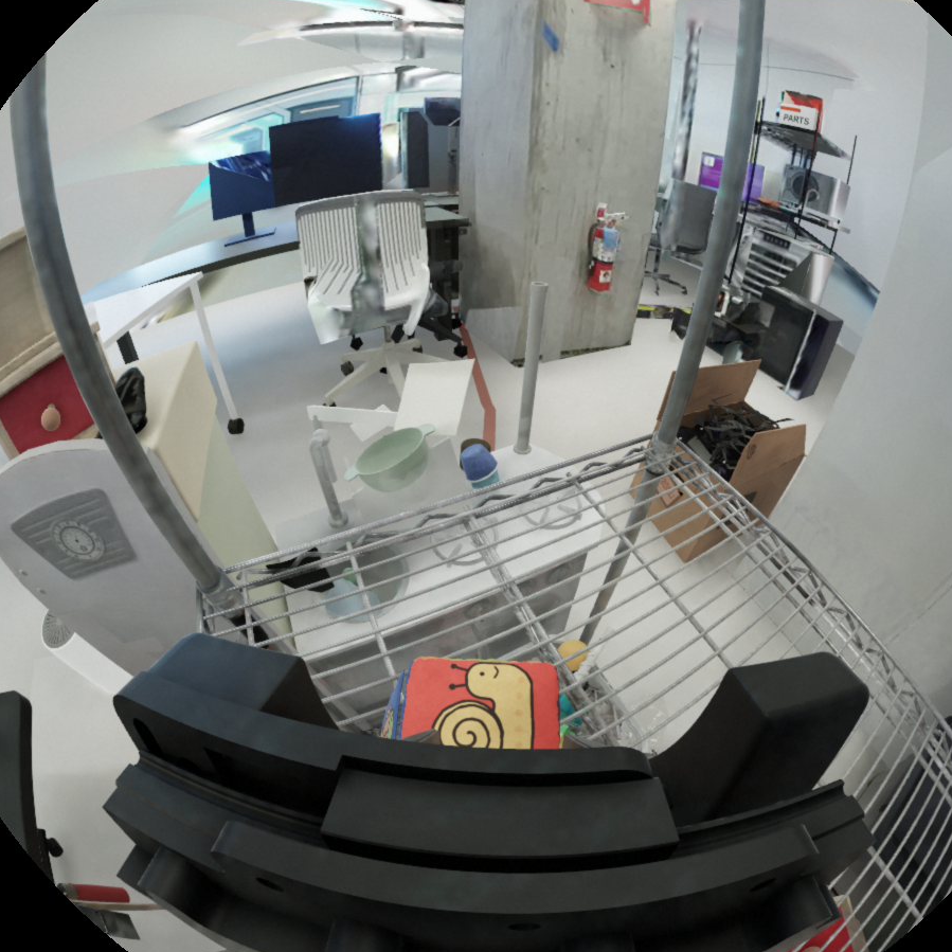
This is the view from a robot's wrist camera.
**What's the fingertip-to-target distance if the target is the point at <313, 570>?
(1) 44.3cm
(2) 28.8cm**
(2) 28.8cm

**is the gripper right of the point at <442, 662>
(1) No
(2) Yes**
(2) Yes

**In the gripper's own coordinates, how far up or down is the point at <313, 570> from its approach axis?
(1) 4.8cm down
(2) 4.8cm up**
(1) 4.8cm down

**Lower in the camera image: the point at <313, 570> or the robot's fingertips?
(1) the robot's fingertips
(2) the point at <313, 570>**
(1) the robot's fingertips

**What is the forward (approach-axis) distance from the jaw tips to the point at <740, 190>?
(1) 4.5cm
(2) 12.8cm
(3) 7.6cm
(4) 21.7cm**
(4) 21.7cm

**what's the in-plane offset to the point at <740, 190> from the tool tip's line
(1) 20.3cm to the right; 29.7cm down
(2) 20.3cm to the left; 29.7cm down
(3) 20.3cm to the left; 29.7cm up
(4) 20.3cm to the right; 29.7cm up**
(4) 20.3cm to the right; 29.7cm up

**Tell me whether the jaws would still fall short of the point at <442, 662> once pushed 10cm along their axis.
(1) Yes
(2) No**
(2) No

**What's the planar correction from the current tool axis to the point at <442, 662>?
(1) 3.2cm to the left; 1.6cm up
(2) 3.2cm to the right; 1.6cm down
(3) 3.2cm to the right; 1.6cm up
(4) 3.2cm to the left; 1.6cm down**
(4) 3.2cm to the left; 1.6cm down

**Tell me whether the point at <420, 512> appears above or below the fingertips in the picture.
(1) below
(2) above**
(2) above

